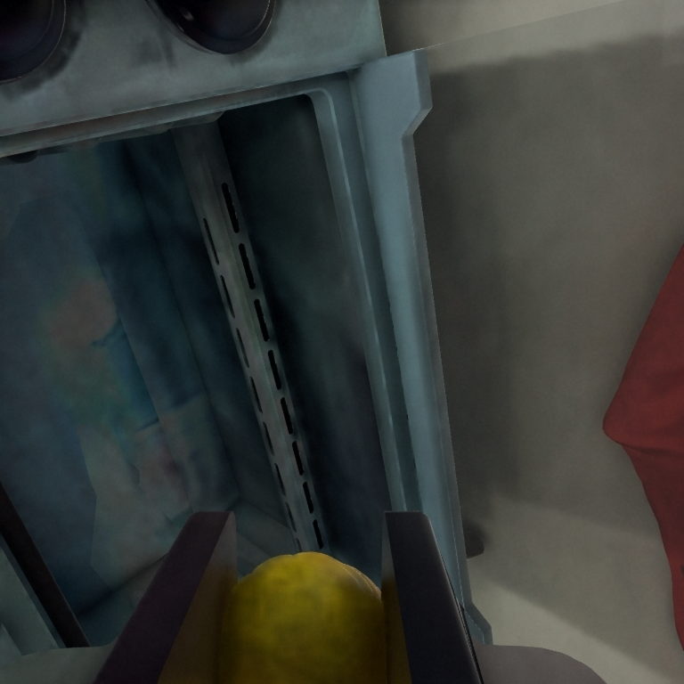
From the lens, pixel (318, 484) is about thirty centimetres away.
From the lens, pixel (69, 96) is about twelve centimetres away.
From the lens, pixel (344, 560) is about thirty-two centimetres away.
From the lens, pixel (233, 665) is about seven centimetres away.
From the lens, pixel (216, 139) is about twenty-two centimetres away.
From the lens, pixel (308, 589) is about seven centimetres away.
